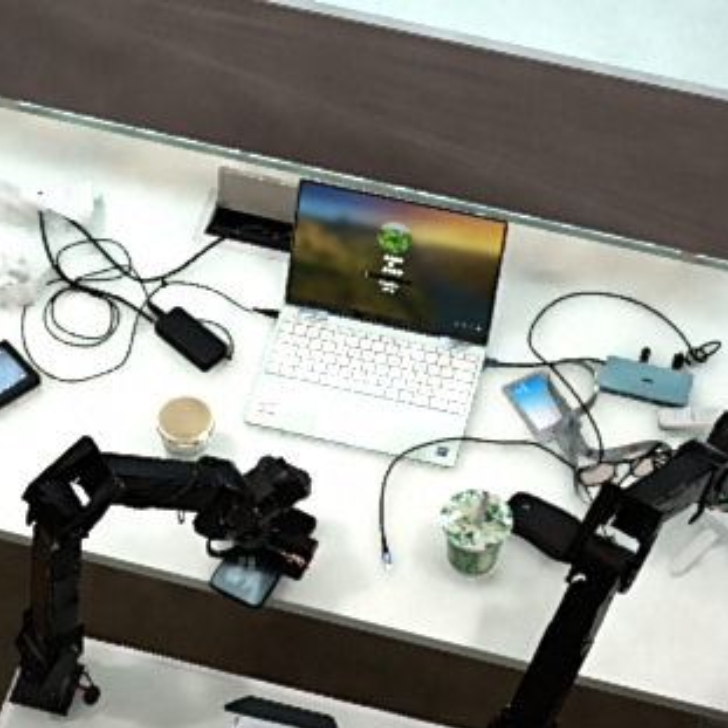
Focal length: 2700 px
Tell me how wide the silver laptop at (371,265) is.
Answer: Approx. 1.0 ft
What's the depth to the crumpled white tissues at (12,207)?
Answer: Approx. 12.9 ft
